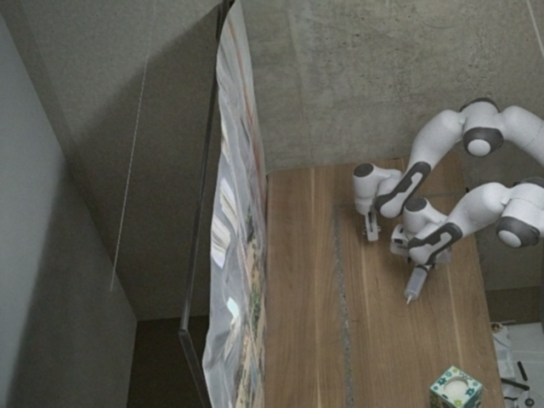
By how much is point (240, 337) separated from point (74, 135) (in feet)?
4.834

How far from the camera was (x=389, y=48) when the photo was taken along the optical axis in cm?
351.6

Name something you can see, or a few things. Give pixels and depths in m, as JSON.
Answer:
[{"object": "clear syringe", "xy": [422, 272], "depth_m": 3.398}]

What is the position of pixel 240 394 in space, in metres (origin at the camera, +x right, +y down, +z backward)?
(-0.081, 0.500, -2.681)

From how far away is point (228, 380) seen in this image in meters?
2.566

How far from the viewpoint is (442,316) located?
3316 mm

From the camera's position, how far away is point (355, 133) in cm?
380.0

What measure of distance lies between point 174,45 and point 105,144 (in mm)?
543

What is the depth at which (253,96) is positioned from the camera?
3603 millimetres

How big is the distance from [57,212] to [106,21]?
745 millimetres

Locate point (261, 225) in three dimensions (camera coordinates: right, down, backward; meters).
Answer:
(-0.038, 0.077, -3.629)

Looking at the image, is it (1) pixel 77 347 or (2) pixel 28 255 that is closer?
(2) pixel 28 255

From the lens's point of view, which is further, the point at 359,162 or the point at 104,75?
the point at 359,162

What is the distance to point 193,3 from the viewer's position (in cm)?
339.1

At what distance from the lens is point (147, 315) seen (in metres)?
4.590

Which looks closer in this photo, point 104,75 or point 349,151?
point 104,75

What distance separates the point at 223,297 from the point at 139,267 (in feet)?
6.245

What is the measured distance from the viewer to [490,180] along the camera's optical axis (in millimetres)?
3970
